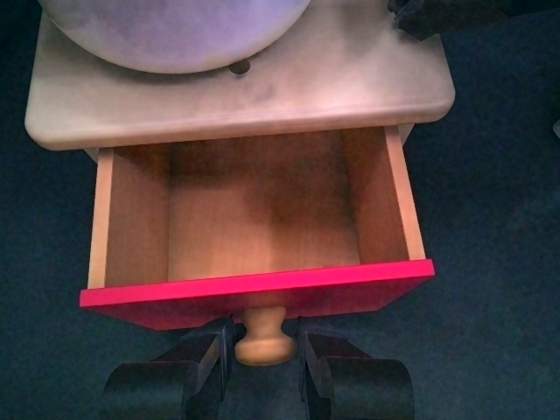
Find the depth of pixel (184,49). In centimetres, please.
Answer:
12.9 centimetres, roughly.
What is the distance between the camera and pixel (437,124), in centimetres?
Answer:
It's about 27.2 centimetres away.
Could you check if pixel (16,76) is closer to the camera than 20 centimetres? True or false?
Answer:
false
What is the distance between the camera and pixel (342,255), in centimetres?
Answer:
Around 22.4 centimetres.
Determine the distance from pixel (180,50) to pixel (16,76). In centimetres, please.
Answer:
Around 22.1 centimetres, point to point.
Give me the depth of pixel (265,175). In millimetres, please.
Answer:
Maybe 241 millimetres.
